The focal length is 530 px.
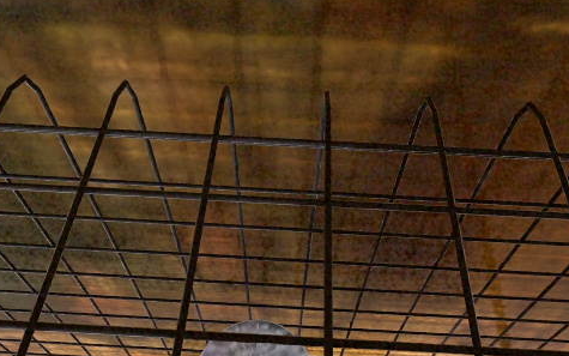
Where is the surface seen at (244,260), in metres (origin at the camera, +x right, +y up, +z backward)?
(-0.008, -0.017, -0.110)

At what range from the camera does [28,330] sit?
0.152 feet

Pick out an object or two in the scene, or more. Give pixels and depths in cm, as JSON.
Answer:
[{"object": "black wire rack", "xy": [330, 143], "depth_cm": 6.1}]

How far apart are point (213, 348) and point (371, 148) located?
0.148 ft

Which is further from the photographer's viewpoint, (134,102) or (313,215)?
(313,215)

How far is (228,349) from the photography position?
0.280 ft

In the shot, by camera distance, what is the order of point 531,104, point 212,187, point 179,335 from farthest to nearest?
point 212,187
point 531,104
point 179,335

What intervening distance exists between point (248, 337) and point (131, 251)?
2.69 inches

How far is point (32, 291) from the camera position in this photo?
0.424 feet

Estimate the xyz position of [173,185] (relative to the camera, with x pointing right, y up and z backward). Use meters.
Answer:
(-0.019, -0.001, -0.088)

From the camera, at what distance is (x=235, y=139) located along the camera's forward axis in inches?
2.40

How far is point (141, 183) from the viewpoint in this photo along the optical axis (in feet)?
0.29

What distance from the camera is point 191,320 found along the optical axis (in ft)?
0.46

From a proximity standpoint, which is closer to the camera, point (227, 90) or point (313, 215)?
point (227, 90)

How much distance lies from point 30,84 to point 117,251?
0.155 feet

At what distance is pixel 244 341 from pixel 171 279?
76 mm

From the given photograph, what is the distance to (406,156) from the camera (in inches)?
3.12

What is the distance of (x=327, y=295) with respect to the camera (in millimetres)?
49
